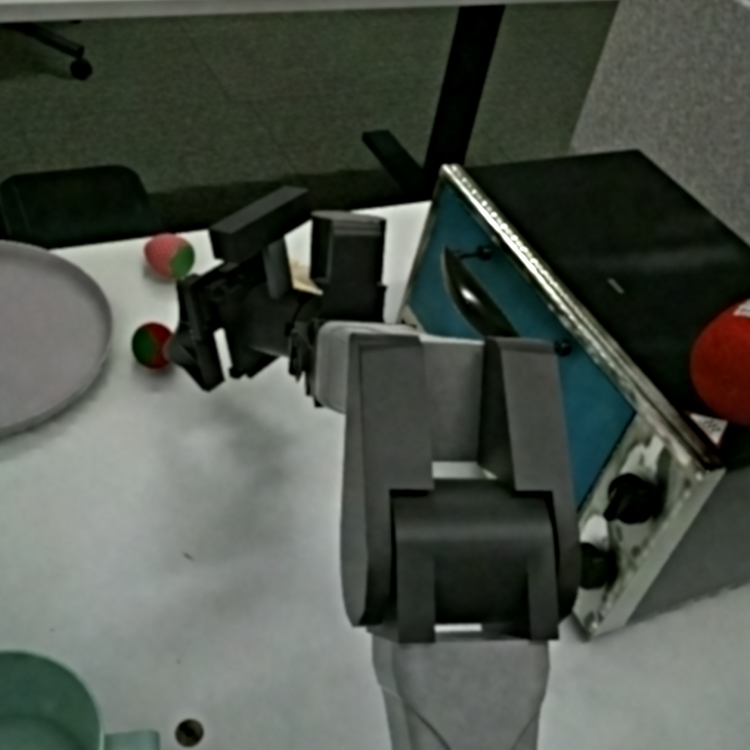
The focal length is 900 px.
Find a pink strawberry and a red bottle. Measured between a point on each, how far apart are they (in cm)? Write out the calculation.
Pink strawberry: at (170, 262), depth ~ 93.4 cm
Red bottle: at (733, 362), depth ~ 56.6 cm
Offset across the image ~ 43.4 cm
Depth offset = 93.4 - 56.6 = 36.8 cm
Straight-line distance = sqrt(offset across the image**2 + depth offset**2) = sqrt(43.4**2 + 36.8**2) = 56.9 cm
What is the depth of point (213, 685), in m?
0.64
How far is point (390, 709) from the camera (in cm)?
37.6
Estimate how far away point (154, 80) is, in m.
2.51
